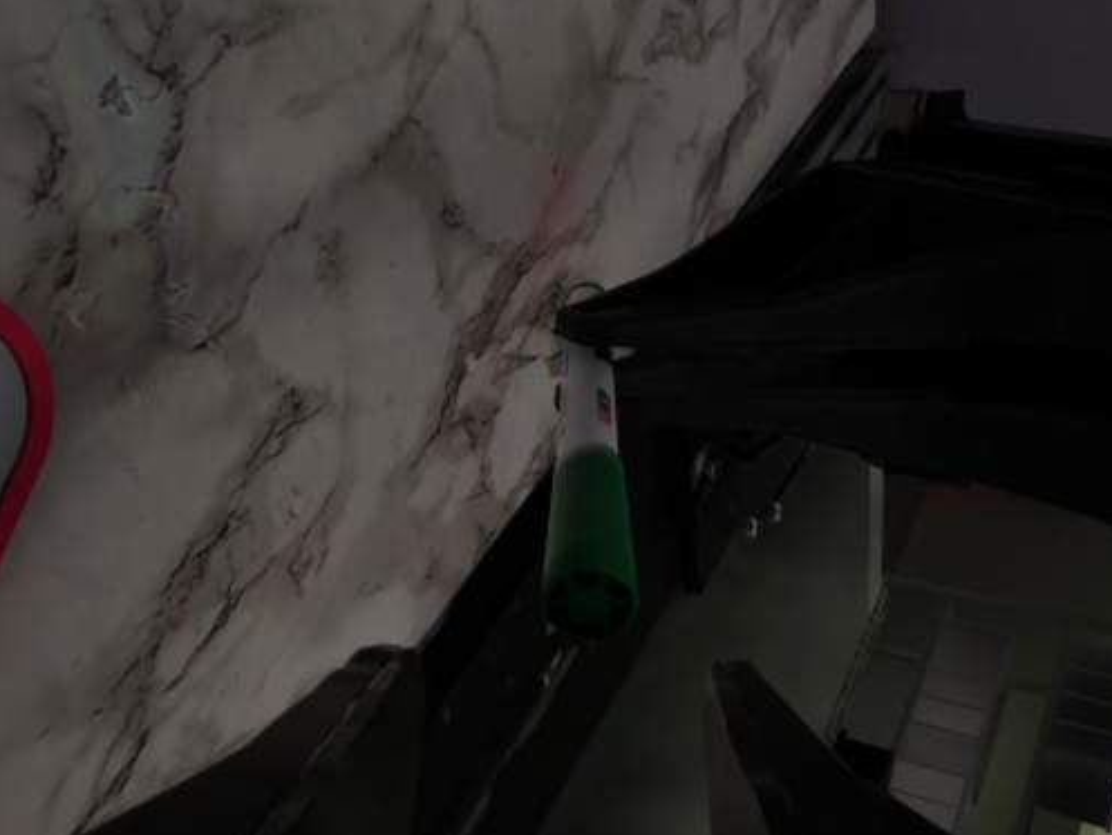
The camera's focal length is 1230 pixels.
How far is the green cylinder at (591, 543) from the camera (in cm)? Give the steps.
True size ≈ 1.1 cm
Endpoints: (545, 543), (630, 543)
Size in pixels = 630 - 545 = 85 px
Distance = focal length · true size / size in pixels = 1230 · 1.1 / 85 = 15.9 cm
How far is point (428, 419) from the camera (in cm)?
40.1
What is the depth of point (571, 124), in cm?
45.0
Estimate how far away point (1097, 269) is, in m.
0.212
